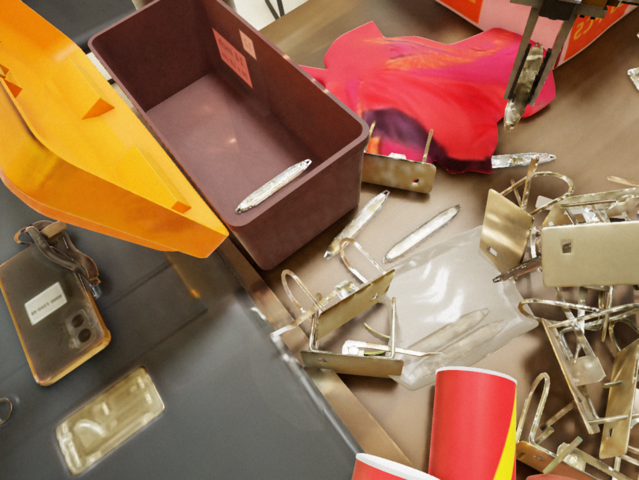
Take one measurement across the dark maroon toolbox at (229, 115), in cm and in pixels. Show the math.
Physical size ~ 16.8 cm
Edges: (175, 159), (297, 63)
Apparent size = sqrt((297 - 175)**2 + (159 - 63)**2) = 155 px
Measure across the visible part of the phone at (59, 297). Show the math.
Physical size ~ 9.9 cm
Edges: (11, 315), (100, 282)
Apparent size = sqrt((100 - 11)**2 + (315 - 282)**2) = 95 px
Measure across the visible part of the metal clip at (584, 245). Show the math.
Physical size ~ 5.5 cm
Edges: (584, 224), (586, 286)
Apparent size = sqrt((586 - 584)**2 + (286 - 224)**2) = 62 px
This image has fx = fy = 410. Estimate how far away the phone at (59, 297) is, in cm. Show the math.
Distance from the camera = focal length * physical size / apparent size = 410 * 9.9 / 95 = 42.7 cm
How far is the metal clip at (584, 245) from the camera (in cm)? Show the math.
Distance from the camera = focal length * physical size / apparent size = 410 * 5.5 / 62 = 36.4 cm
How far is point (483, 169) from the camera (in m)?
0.510
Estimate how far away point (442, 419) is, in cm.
35.1
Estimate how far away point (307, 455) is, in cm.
37.3
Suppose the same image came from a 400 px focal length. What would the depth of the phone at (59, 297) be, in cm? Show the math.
Distance from the camera = focal length * physical size / apparent size = 400 * 9.9 / 95 = 41.7 cm
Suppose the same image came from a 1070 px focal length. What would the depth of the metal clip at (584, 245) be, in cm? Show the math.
Distance from the camera = focal length * physical size / apparent size = 1070 * 5.5 / 62 = 94.9 cm
